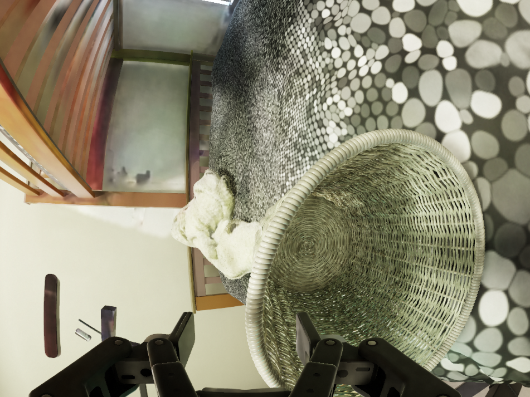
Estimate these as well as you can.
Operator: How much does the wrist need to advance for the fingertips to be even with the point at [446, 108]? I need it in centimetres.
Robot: 9.3 centimetres
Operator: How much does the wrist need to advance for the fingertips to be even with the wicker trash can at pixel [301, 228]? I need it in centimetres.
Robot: 29.0 centimetres
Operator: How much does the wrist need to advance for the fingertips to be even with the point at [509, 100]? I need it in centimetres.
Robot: 1.0 centimetres
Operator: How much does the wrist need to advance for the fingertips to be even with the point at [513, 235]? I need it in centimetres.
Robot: 1.3 centimetres
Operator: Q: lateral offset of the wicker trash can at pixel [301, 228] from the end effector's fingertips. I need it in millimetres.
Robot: right: 97 millimetres
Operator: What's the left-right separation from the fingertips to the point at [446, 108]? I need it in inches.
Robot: right: 10.3 inches
